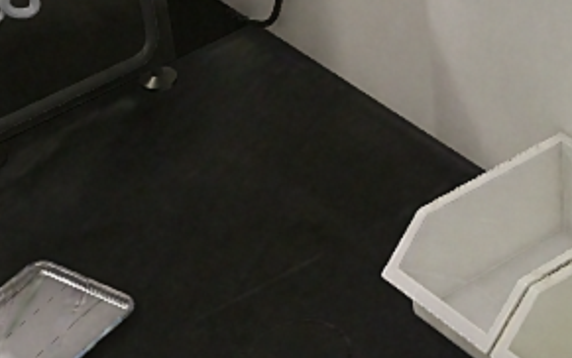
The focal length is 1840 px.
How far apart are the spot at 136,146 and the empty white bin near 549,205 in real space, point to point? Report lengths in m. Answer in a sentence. It comes to 0.51m.
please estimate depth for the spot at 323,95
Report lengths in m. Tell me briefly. 2.22m from the camera.
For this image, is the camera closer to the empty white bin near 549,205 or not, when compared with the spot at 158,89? Yes.
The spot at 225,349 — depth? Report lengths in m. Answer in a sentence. I'd estimate 1.87m.
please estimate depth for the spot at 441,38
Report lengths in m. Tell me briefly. Roughly 2.02m.
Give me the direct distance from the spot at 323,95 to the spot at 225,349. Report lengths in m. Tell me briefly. Roughly 0.46m in a straight line.
